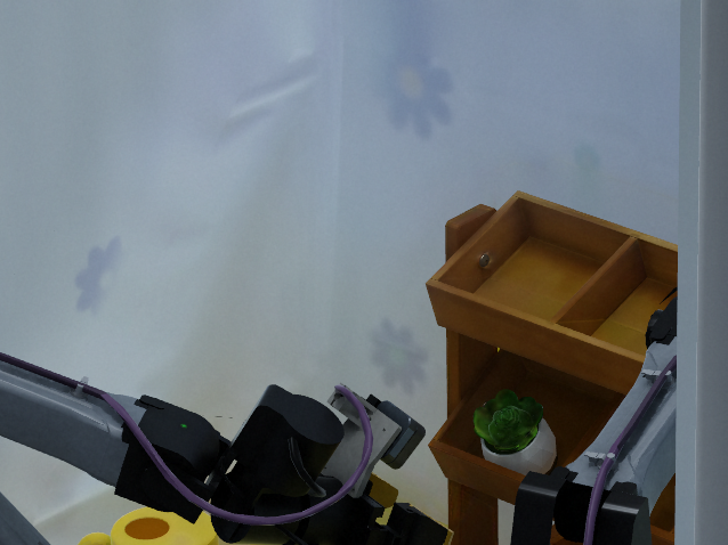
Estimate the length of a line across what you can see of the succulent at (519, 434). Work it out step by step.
Real size ~ 5.8 cm
Edge pixels: (482, 450), (547, 423)
Size in the image = sqrt((547 - 482)**2 + (450 - 423)**2) = 70 px
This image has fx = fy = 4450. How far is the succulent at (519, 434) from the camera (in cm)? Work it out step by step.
Depth = focal length * real size / size in the image = 4450 * 5.8 / 70 = 368.7 cm
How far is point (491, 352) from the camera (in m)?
3.76
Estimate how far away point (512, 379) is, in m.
3.78
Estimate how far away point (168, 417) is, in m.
3.52
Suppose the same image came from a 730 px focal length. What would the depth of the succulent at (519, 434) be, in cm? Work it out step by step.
Depth = focal length * real size / size in the image = 730 * 5.8 / 70 = 60.5 cm
